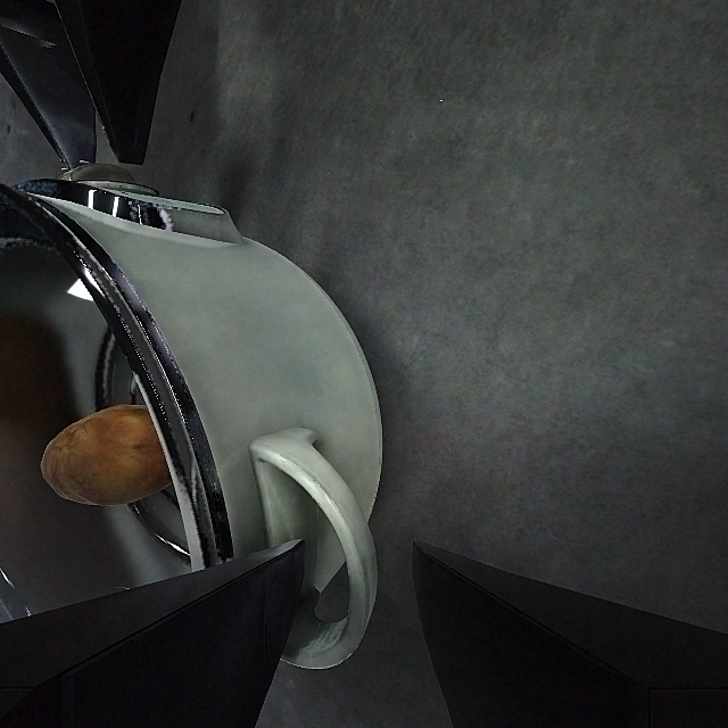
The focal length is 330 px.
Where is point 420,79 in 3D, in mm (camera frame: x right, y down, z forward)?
(30, -152, 177)

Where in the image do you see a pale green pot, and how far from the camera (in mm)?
(297, 469), 91 mm

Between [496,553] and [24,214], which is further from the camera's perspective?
[496,553]

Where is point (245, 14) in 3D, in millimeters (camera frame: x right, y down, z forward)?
(-77, -226, 215)

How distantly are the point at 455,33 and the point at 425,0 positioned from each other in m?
0.025

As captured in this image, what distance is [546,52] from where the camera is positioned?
15.4 cm

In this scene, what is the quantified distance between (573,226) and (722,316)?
2.81 inches

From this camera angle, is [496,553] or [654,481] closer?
[654,481]

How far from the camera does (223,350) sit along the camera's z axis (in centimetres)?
10.5

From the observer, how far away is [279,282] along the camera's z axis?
15.2cm

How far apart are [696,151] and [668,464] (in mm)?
136

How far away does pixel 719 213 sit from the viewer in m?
0.137

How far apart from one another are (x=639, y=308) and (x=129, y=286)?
0.201m

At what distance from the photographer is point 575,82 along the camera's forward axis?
15.1 cm

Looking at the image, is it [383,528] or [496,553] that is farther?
[383,528]

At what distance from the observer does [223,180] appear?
0.787ft

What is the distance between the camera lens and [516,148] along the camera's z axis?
16.3 cm

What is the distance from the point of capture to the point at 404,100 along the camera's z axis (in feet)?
0.597
